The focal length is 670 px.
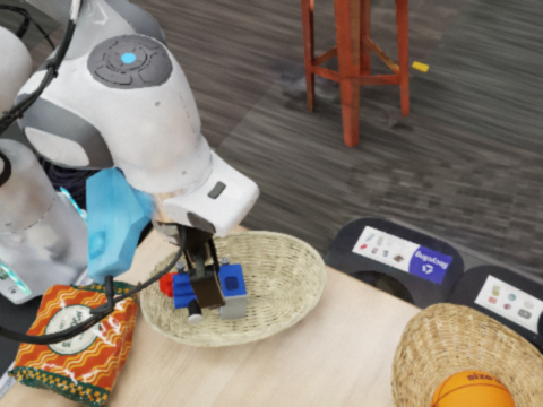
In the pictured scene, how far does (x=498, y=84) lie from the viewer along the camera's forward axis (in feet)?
8.239

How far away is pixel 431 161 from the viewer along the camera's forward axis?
2.313 metres

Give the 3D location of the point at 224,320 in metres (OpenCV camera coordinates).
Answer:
(-0.060, 0.151, 0.866)

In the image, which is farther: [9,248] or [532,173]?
[532,173]

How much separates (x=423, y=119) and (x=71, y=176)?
1575 mm

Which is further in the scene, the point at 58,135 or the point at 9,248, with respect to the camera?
the point at 9,248

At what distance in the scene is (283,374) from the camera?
0.815 m

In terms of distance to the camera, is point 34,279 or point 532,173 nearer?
point 34,279

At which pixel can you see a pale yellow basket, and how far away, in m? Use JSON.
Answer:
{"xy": [162, 325], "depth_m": 0.836}

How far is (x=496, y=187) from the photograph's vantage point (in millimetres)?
2204

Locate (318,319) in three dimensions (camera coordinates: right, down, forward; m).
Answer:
(0.060, 0.148, 0.857)

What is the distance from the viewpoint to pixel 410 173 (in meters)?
2.290

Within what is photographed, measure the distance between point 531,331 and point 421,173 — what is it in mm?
1051

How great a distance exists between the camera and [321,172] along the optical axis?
2.346 metres

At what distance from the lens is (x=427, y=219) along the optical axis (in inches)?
84.97

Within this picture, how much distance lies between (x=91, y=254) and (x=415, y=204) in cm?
167.0

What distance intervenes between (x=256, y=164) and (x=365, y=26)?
0.636m

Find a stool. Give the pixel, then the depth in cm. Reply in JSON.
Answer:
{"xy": [351, 15], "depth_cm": 199.9}

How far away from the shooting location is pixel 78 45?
64.6cm
